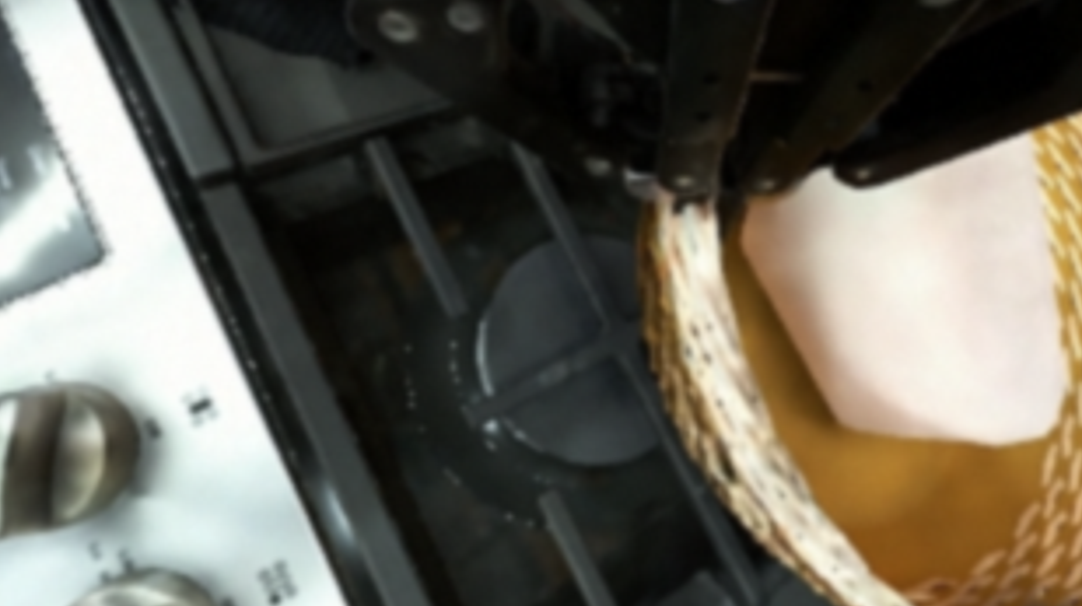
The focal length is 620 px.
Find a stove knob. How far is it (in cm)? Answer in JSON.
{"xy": [29, 436], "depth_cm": 19.7}
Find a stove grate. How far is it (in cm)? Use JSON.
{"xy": [376, 169], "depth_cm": 25.5}
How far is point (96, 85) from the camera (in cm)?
24.8
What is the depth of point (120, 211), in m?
0.24
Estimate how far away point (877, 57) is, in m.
0.08
